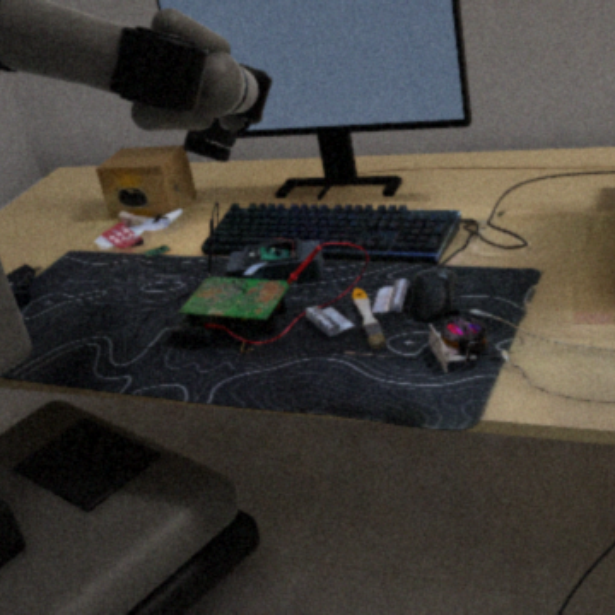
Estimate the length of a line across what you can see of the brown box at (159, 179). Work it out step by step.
Actual span ~ 18.4 cm
Opposite edges: (102, 194), (191, 172)
Apparent span = sqrt((191 - 102)**2 + (194 - 172)**2) = 92 px
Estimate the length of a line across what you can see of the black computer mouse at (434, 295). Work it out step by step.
Actual span ~ 6.0 cm
Opposite edges: (411, 291), (452, 298)
Apparent span = sqrt((452 - 411)**2 + (298 - 291)**2) = 42 px
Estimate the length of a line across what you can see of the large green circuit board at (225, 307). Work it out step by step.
Actual span ~ 15.6 cm
Opposite edges: (184, 305), (286, 311)
Apparent span = sqrt((286 - 184)**2 + (311 - 305)**2) = 102 px
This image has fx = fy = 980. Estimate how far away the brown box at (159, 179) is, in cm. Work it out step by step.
Depth = focal length * actual span / apparent span = 980 * 18.4 / 92 = 196.0 cm
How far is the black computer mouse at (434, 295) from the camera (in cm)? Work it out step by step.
Depth = focal length * actual span / apparent span = 980 * 6.0 / 42 = 140.0 cm
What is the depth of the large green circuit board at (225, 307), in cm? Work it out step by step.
Depth = focal length * actual span / apparent span = 980 * 15.6 / 102 = 149.9 cm
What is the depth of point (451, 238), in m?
1.587
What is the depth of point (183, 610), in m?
1.388
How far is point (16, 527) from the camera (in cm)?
135.4
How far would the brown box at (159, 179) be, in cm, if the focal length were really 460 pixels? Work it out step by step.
Depth = focal length * actual span / apparent span = 460 * 18.4 / 92 = 92.0 cm
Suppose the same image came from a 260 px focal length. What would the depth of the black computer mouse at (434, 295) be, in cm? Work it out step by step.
Depth = focal length * actual span / apparent span = 260 * 6.0 / 42 = 37.1 cm
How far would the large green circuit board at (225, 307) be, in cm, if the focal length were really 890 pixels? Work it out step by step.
Depth = focal length * actual span / apparent span = 890 * 15.6 / 102 = 136.1 cm
